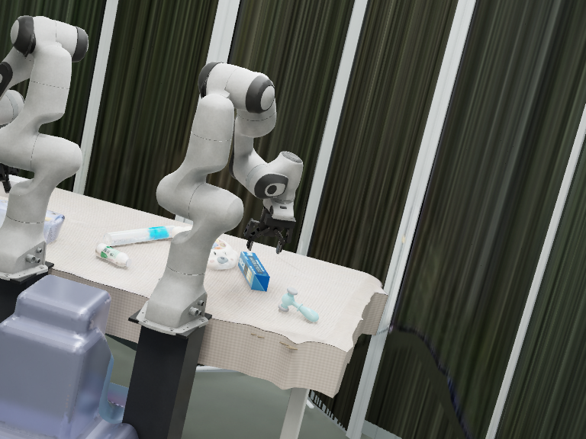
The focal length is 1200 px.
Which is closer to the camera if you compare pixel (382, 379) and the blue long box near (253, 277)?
The blue long box near (253, 277)
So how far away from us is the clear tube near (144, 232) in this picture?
~3.84m
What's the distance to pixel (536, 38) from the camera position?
~3.91m
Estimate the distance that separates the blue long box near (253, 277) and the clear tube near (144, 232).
~0.43m
